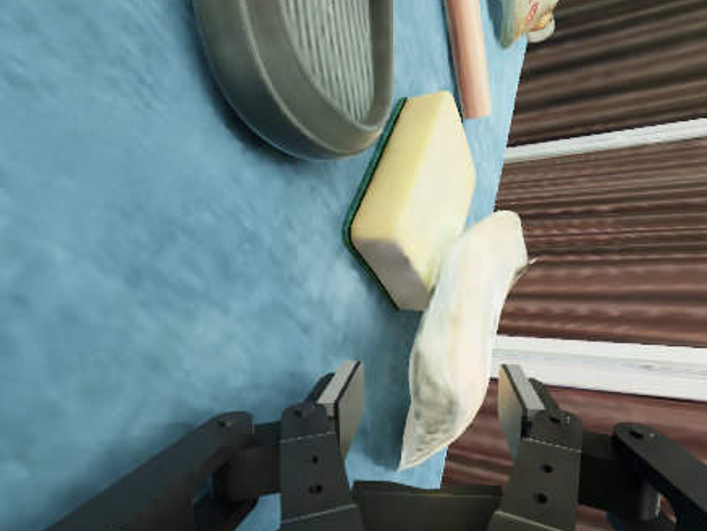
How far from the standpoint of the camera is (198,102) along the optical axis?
0.13 meters

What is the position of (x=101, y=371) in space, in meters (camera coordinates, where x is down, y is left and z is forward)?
(0.025, 0.058, 0.104)

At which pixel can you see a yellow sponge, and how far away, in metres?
(414,198), 0.181 metres

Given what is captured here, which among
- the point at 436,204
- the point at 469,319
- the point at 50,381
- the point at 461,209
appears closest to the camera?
the point at 50,381

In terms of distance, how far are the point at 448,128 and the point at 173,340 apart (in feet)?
0.57

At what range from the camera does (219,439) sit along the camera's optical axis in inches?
3.95

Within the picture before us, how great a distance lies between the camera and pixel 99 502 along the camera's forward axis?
3.22 inches

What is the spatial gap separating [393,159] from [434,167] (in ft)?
0.07

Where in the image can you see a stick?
[465,38]

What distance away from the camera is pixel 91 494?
0.10 meters

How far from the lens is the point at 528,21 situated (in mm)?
414

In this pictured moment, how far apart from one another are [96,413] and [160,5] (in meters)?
0.11

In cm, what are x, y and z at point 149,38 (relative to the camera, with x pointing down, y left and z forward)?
(-6.0, 5.2, 11.6)

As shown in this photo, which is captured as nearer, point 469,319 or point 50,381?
point 50,381

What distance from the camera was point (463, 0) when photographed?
280 mm

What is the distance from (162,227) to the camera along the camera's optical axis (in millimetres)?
117

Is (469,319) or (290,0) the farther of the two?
(469,319)

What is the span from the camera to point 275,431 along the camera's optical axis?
11.1 cm

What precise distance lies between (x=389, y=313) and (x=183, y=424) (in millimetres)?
122
